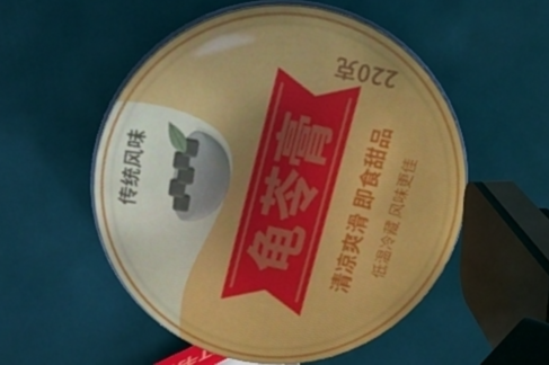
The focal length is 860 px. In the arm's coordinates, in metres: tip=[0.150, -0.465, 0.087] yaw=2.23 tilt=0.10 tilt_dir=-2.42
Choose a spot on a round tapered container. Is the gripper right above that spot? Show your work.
Round tapered container: pixel (335, 205)
Going straight down, the gripper lands at: (214, 191)
Gap right in the picture: about 0.024 m
Gap up in the picture: about -0.003 m
Picture right, in the arm's axes = (cos(yaw), sin(yaw)) = (cos(2.23), sin(2.23)) = (-0.612, 0.790)
Picture up, in the arm's axes = (-sin(yaw), cos(yaw)) = (-0.790, -0.612)
Move = gap right * picture right + gap up * picture up = 0.024 * (-0.612, 0.790) + (-0.003) * (-0.790, -0.612) = (-0.012, 0.021) m
Goal = tip + move = (0.150, -0.465) + (-0.012, 0.021) = (0.138, -0.444) m
Distance to move = sqrt((-0.012)^2 + 0.021^2) = 0.024 m
Lined up (within 0.02 m)? 0.024 >= 0.02, so no
